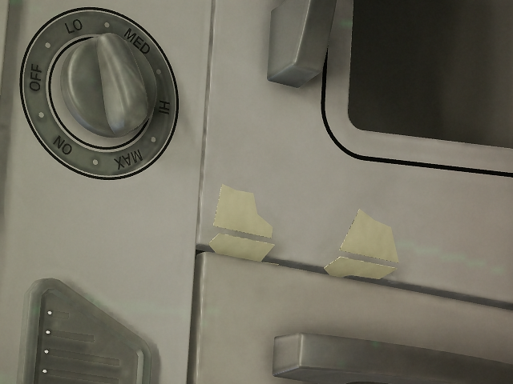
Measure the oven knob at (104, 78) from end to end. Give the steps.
Actual size ≈ 3.4 cm
Opposite edges: (85, 40), (131, 132)
Size in the image = sqrt((131 - 85)^2 + (132 - 40)^2) = 103 px
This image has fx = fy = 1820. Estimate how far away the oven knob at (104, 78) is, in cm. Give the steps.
Distance from the camera = focal length * actual size / size in the image = 1820 * 3.4 / 103 = 60.1 cm
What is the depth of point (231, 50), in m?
0.635
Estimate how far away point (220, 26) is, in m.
0.634
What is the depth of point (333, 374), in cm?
61.1
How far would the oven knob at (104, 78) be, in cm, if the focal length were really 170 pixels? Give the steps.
Distance from the camera = focal length * actual size / size in the image = 170 * 3.4 / 103 = 5.6 cm
